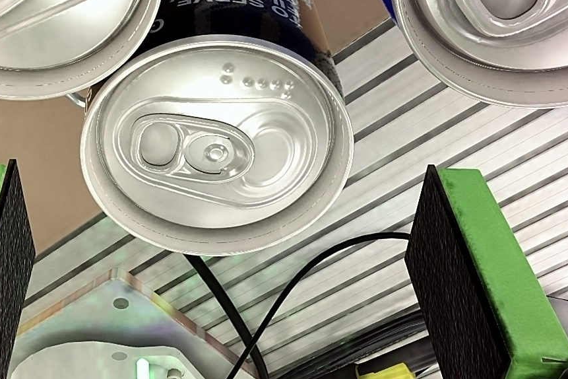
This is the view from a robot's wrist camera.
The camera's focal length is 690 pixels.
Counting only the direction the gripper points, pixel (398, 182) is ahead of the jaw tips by 28 cm.
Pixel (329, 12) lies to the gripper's right.
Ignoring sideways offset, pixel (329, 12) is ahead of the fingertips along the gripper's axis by 14 cm.
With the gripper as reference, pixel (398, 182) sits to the right.
